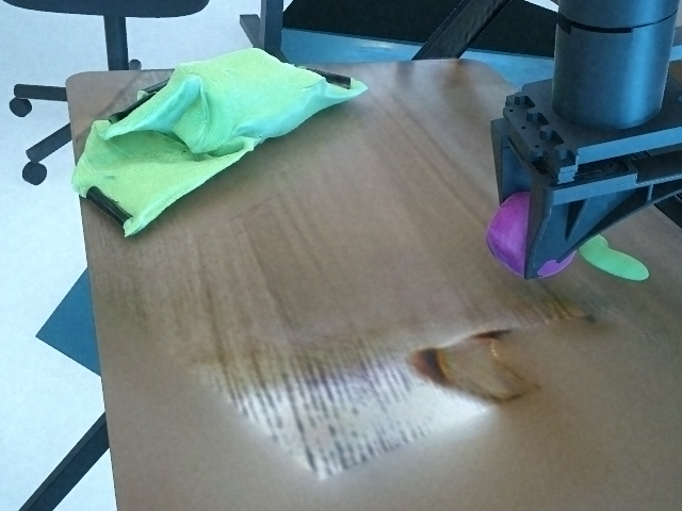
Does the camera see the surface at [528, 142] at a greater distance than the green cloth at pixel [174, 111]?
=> No
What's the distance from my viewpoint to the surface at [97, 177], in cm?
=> 50.4cm
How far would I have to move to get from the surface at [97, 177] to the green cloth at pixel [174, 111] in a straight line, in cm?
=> 8.0cm
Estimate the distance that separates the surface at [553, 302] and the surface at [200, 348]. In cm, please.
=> 23.0cm
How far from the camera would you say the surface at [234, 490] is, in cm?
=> 33.0cm
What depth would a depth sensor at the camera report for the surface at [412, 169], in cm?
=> 58.1cm
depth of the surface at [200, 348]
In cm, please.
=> 39.8cm
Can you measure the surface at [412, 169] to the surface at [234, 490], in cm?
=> 32.7cm
